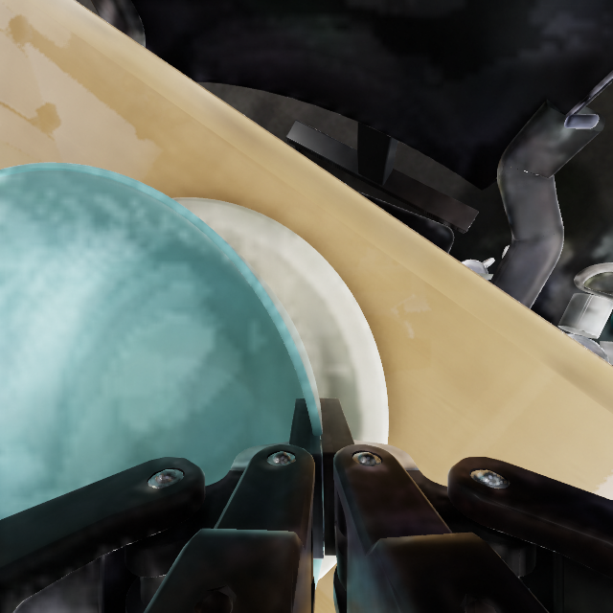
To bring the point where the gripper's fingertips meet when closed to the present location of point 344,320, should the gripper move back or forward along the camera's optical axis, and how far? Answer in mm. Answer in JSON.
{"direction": "forward", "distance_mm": 43}

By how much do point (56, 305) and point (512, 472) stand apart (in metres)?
0.18

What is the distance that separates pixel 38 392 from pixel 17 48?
0.24 m

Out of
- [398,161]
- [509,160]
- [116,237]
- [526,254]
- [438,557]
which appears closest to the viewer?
[438,557]

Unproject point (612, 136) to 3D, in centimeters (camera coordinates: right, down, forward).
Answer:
(84.9, -47.2, 82.7)

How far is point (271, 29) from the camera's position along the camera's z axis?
11.74 inches

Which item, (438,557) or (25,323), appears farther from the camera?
(25,323)

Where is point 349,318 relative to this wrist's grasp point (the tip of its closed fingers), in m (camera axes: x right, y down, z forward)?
(0.017, -0.034, 0.043)

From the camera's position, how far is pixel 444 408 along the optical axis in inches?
5.98

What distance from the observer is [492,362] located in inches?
5.82

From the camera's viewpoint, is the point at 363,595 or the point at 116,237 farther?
the point at 116,237

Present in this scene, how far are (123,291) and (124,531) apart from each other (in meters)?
0.14

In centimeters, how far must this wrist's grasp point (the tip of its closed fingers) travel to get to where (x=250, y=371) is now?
5.6

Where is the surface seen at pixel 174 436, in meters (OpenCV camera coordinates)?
(-0.068, 0.067, 0.154)

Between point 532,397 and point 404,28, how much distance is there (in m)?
0.29

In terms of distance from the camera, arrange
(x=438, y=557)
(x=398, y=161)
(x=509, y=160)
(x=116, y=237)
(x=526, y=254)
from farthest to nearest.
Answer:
(x=398, y=161) > (x=526, y=254) > (x=509, y=160) > (x=116, y=237) > (x=438, y=557)

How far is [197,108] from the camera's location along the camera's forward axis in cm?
18.0

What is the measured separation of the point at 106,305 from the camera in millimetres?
152

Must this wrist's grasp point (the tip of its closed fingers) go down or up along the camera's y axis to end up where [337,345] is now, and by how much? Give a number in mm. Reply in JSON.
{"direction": "up", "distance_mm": 21}

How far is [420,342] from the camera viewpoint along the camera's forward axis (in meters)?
0.15

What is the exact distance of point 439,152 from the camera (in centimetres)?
29.6

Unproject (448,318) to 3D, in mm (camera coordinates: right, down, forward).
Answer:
(73, 6, 152)

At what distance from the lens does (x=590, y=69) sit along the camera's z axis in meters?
0.18

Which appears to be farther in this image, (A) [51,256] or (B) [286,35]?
(B) [286,35]

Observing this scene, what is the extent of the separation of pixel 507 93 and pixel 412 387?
23.2 centimetres

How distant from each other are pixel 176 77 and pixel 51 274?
0.459 feet

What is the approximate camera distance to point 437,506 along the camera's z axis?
4.9 cm
